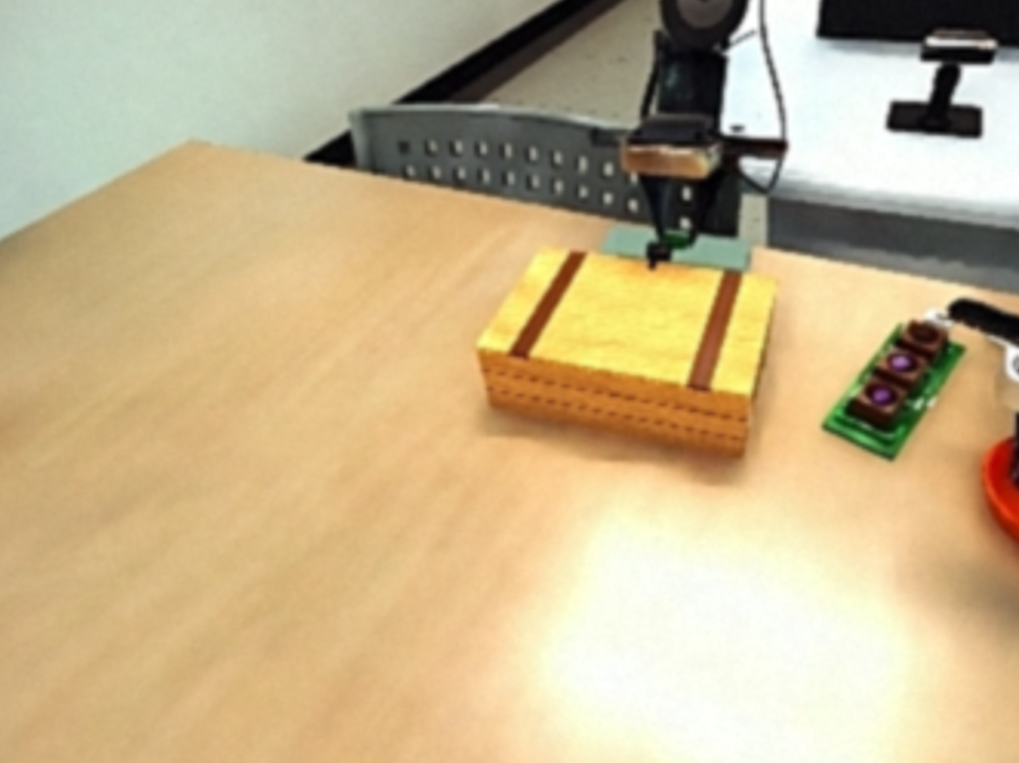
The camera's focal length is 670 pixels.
(1) What is the width of the chest, in mm? Reply in plain English.
Solution: Just about 202 mm.
(2) what is distance of the tray at pixel column 866, row 438 to the camera
(in mm) Reply in plain English.
Solution: 481 mm from the camera.
